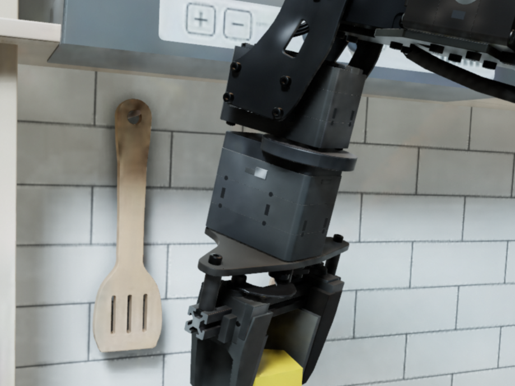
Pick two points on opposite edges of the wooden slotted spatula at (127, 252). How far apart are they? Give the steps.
True span ≈ 15.3 cm
Opposite edges: (127, 99), (127, 350)
Span in pixels = 350 − 99 = 251 px
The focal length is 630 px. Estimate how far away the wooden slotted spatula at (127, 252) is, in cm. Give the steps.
Distance = focal length × true span / span in pixels = 630 × 15.3 / 251 = 38.4 cm
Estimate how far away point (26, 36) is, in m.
0.277
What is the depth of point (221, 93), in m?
0.420
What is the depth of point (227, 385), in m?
0.252
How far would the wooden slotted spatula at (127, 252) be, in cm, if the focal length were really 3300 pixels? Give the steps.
Distance = focal length × true span / span in pixels = 3300 × 15.3 / 251 = 201.2 cm
